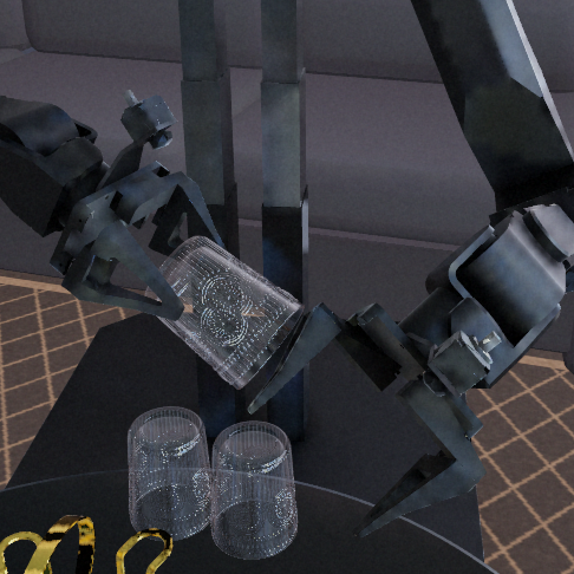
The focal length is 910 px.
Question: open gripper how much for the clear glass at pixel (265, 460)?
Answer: 2.9 inches

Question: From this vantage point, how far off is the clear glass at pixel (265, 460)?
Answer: 30.4 inches

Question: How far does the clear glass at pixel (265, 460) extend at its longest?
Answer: 4.7 inches

